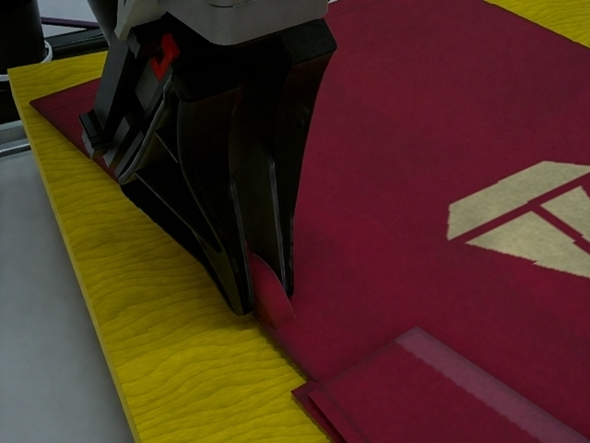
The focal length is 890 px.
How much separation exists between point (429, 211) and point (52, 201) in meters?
0.196

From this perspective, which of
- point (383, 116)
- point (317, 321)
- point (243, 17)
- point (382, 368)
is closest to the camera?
point (243, 17)

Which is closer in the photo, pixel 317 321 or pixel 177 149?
pixel 177 149

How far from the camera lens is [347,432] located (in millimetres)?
328

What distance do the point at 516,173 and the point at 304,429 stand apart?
0.653ft

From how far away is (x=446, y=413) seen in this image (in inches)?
13.12

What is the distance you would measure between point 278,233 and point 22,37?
14.46 inches

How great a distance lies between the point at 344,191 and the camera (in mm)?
449

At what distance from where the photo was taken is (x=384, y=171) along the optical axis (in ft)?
1.522

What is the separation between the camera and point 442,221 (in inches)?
16.95

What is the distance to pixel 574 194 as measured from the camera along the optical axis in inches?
17.73

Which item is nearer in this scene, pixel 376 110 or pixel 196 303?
pixel 196 303

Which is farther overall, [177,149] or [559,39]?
[559,39]

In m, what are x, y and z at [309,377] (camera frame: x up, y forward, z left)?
(-0.062, 0.354, -0.006)

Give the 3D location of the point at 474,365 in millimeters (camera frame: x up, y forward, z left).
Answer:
(-57, 352, -71)

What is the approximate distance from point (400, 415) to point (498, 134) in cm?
21.4

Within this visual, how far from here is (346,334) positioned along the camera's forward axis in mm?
370

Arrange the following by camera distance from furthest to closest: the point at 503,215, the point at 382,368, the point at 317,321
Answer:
the point at 503,215 > the point at 317,321 > the point at 382,368

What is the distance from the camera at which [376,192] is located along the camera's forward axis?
449mm

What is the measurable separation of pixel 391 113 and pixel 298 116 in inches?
7.13

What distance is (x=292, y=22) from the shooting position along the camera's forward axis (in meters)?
0.258

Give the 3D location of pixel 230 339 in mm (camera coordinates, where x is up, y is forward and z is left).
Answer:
(-50, 375, 27)
